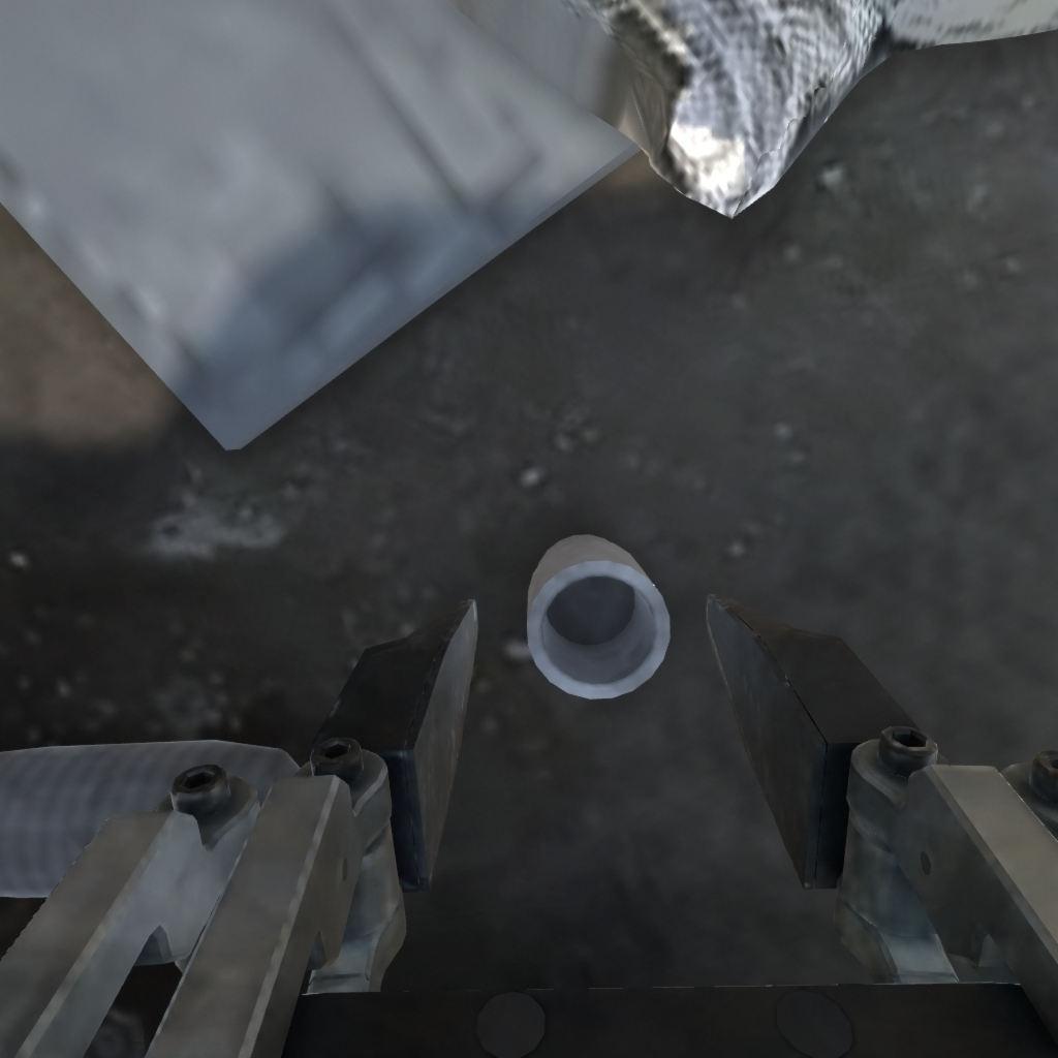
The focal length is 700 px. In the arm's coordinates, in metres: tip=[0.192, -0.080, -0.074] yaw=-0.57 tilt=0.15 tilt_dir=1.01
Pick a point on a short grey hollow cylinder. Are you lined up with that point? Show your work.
Short grey hollow cylinder: at (581, 640)
Where the gripper would land: (588, 593)
Offset right in the picture ≈ -0.002 m
Offset up in the picture ≈ -0.010 m
Picture right, in the arm's axes = (cos(yaw), sin(yaw)) = (cos(-0.57), sin(-0.57)) = (0.842, -0.540)
Picture up, in the arm's axes = (-sin(yaw), cos(yaw)) = (0.540, 0.842)
Move = offset right × picture right + offset up × picture up = -0.002 × (0.842, -0.540) + (-0.010) × (0.540, 0.842) = (-0.007, -0.007) m
New position = tip + move = (0.192, -0.080) + (-0.007, -0.007) = (0.185, -0.087) m
Distance to move = √((-0.007)² + (-0.007)²) = 0.010 m
Lined up (within 0.02 m)? 0.010 < 0.02, so yes
